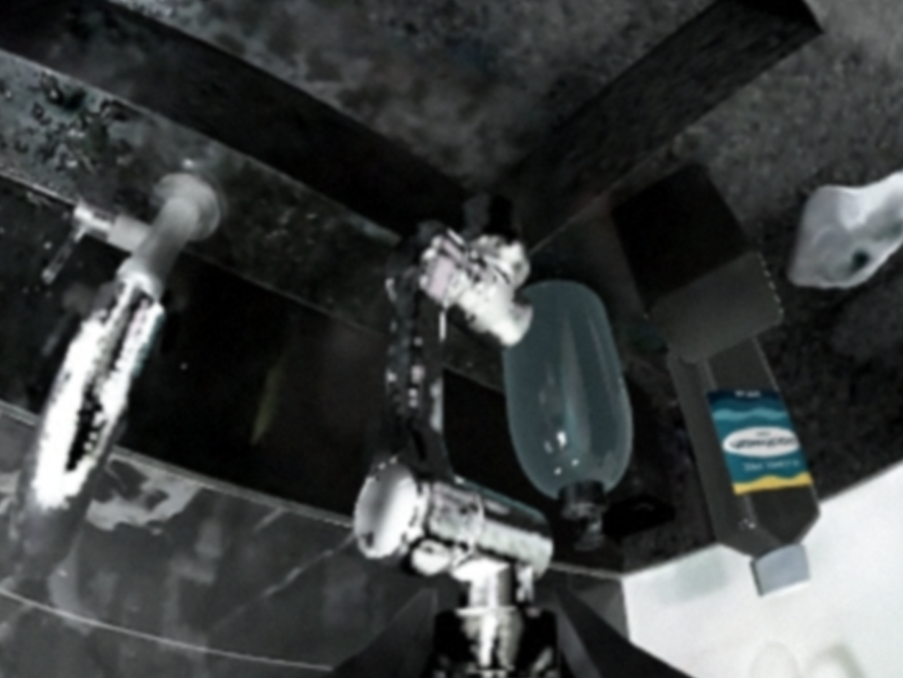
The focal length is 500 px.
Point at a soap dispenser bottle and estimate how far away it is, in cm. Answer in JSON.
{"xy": [569, 385], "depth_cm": 28.1}
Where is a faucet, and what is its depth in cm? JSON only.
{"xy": [190, 213], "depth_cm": 25.1}
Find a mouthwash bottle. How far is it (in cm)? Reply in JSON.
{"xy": [725, 385], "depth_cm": 34.6}
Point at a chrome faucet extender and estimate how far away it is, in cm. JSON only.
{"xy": [425, 538], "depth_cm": 8.3}
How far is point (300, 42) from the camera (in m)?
0.27
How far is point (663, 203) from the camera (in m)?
0.26
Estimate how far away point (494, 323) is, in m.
0.14
